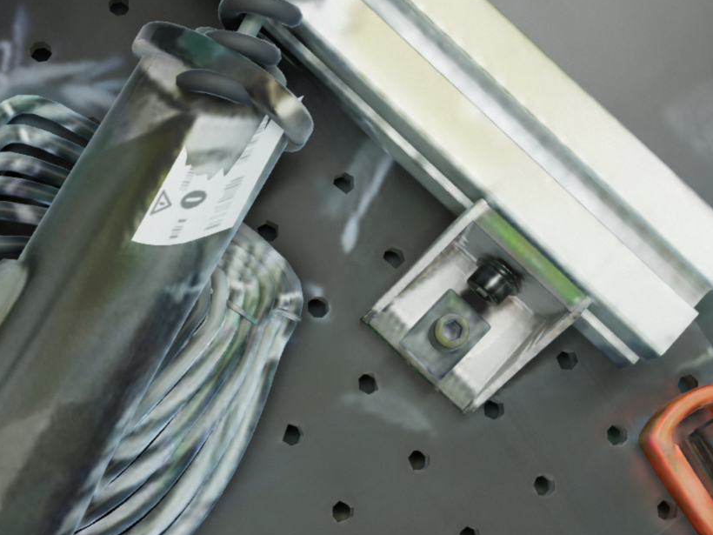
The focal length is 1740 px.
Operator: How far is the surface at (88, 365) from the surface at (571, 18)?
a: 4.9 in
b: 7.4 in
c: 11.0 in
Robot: b
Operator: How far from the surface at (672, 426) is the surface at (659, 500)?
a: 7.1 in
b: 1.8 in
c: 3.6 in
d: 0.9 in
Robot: d
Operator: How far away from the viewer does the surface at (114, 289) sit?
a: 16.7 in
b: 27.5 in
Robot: a
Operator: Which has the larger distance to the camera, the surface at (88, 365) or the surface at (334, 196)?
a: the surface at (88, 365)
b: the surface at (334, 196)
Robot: b
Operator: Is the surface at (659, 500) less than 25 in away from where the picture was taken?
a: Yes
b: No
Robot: a
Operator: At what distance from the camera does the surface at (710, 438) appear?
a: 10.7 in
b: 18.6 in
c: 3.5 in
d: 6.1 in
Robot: b
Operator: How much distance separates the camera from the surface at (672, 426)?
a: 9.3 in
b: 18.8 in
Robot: b
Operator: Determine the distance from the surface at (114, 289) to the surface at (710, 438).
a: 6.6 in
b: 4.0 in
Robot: a
